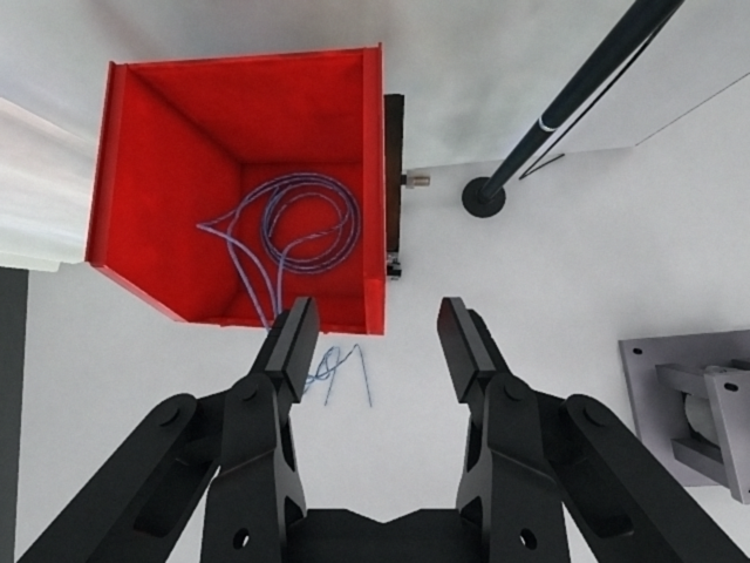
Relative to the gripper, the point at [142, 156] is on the left.
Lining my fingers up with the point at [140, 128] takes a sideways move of 204 mm to the left.
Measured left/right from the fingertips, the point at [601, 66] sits 248 mm to the right.
